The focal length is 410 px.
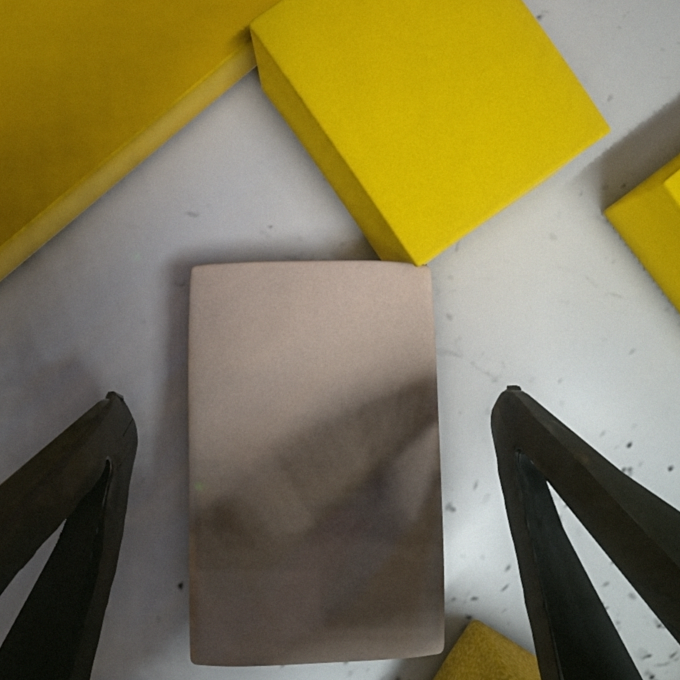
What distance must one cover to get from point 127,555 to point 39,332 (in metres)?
0.08

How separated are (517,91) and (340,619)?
155 millimetres

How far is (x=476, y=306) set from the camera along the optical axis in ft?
0.47

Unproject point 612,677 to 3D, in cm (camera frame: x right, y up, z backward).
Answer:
(5.3, -6.6, -8.3)

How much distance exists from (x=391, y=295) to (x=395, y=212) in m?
0.02

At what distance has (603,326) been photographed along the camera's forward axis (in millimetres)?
147

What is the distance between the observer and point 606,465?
0.253 ft

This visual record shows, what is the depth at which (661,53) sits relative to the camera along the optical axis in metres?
0.15

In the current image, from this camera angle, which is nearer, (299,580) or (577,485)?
(577,485)

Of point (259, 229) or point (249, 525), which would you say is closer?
point (249, 525)

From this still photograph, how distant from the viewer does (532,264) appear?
14.7cm

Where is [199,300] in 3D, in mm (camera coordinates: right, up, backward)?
(-39, 11, -112)

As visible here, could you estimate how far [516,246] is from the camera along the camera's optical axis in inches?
5.76

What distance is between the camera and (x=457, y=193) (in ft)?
0.38

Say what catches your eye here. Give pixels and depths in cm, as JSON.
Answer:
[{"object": "bright yellow cleaning sponge", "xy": [482, 88], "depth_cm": 11.6}]

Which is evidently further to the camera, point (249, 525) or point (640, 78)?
point (640, 78)

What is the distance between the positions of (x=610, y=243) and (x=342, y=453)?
0.12 m

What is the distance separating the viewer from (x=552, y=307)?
0.15 m
